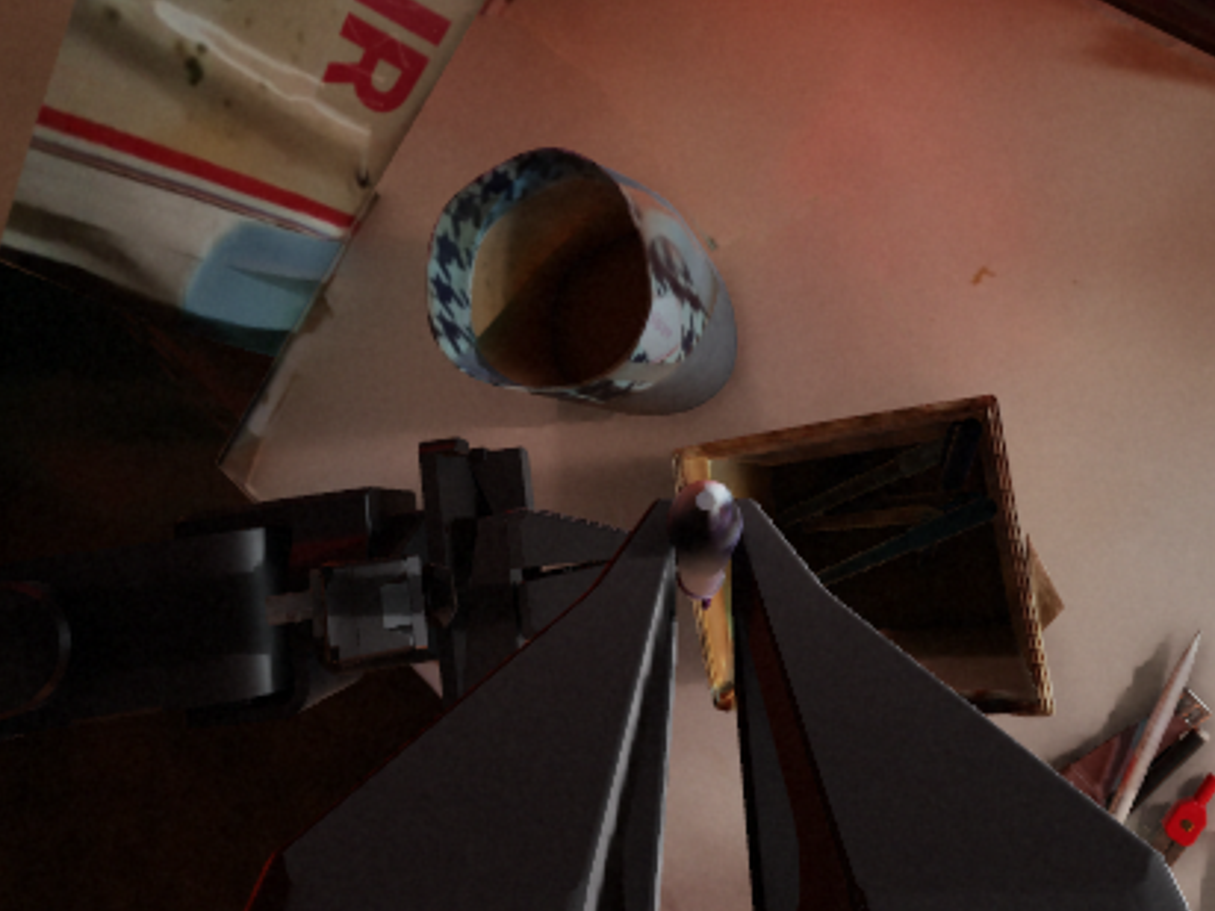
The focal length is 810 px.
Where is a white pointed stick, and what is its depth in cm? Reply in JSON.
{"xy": [1142, 753], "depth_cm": 39.6}
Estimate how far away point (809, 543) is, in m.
0.464
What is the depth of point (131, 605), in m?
0.276
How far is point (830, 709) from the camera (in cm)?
6.2
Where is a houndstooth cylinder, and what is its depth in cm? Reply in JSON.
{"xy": [579, 272], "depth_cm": 52.1}
